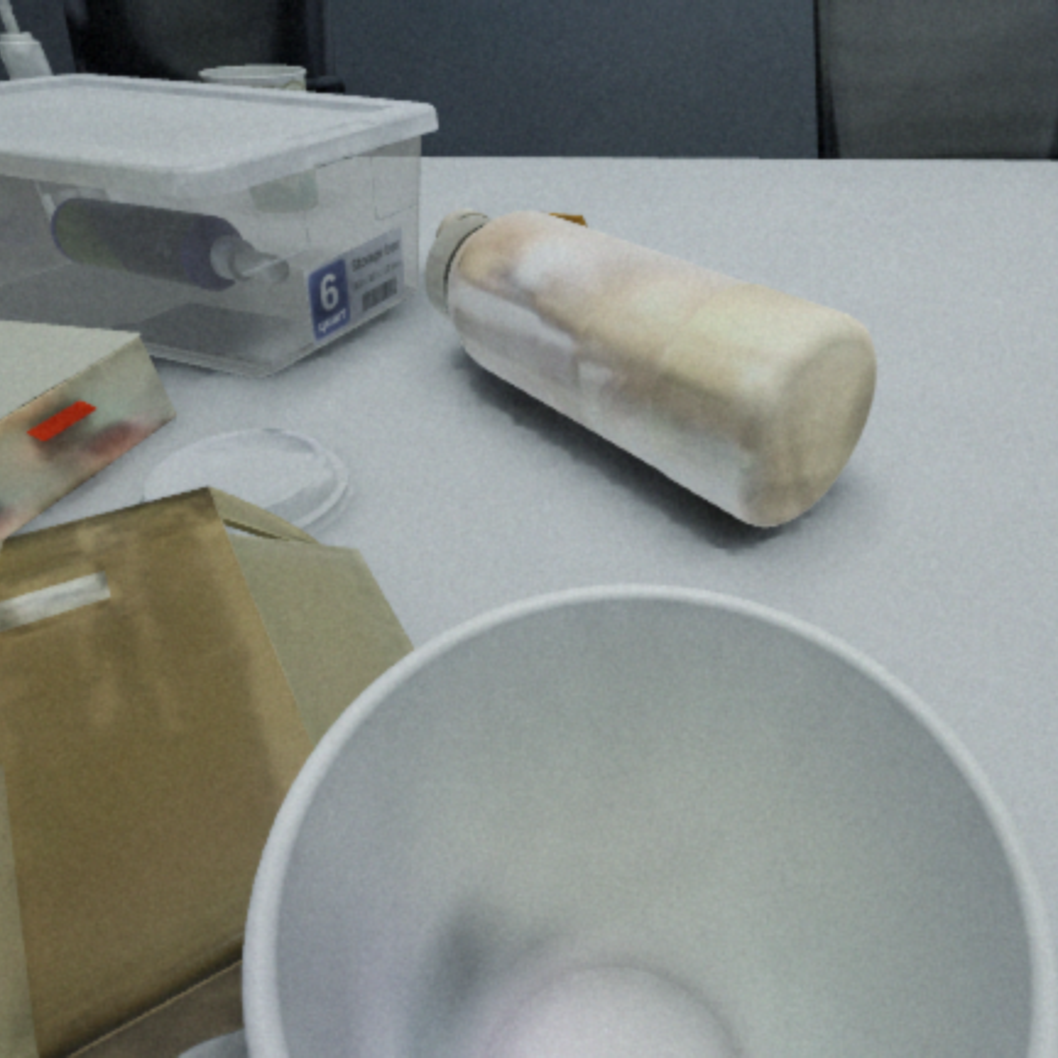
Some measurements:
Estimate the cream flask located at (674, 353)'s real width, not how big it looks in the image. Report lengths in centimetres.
8.5 cm

